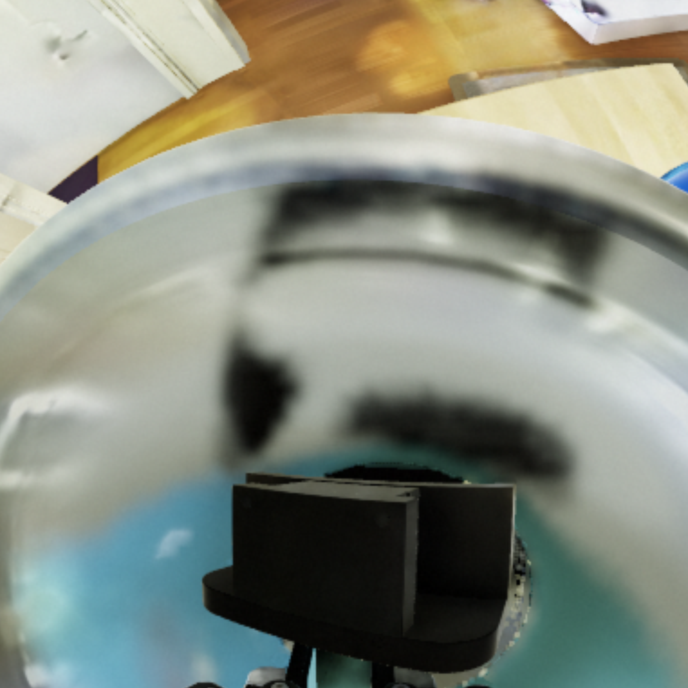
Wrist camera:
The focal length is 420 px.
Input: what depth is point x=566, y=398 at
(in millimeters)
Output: The camera is 107 millimeters from point x=566, y=398.
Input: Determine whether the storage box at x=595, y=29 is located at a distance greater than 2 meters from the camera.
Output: no
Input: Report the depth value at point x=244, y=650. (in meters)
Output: Point x=244, y=650 sits about 0.168 meters away.
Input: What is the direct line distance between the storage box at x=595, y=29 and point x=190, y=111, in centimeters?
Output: Straight line: 147.9 centimeters.
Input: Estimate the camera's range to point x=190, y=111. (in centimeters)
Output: Roughly 138.2 centimeters from the viewpoint.
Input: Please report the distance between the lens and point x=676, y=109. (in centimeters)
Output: Roughly 15.2 centimeters from the viewpoint.
